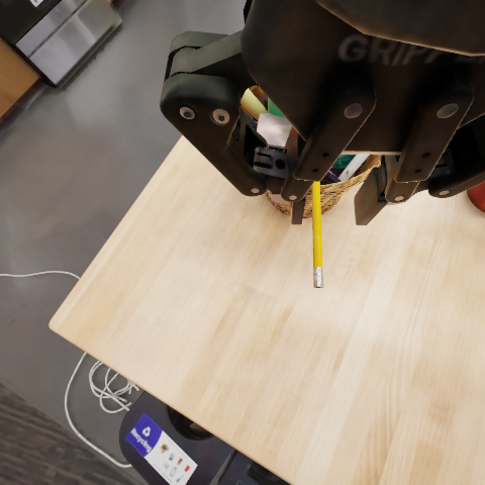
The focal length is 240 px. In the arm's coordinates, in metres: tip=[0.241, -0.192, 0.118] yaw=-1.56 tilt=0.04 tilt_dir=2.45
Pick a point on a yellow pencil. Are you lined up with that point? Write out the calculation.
Yellow pencil: pixel (315, 211)
Spot straight below the gripper: (320, 230)
Gap right in the image ≈ -0.004 m
Gap up in the image ≈ 0.017 m
Image right, in the arm's axes = (cos(yaw), sin(yaw)) = (cos(-1.56), sin(-1.56)) = (0.011, -1.000)
Image up, in the arm's axes = (-sin(yaw), cos(yaw)) = (1.000, 0.011)
Move = gap right × image right + gap up × image up = -0.004 × (0.011, -1.000) + 0.017 × (1.000, 0.011) = (0.017, 0.004) m
Goal = tip + move = (0.241, -0.192) + (0.017, 0.004) = (0.258, -0.188) m
Length of the move = √(0.017² + 0.004²) = 0.017 m
Lined up (within 0.02 m)? 0.017 < 0.02, so yes
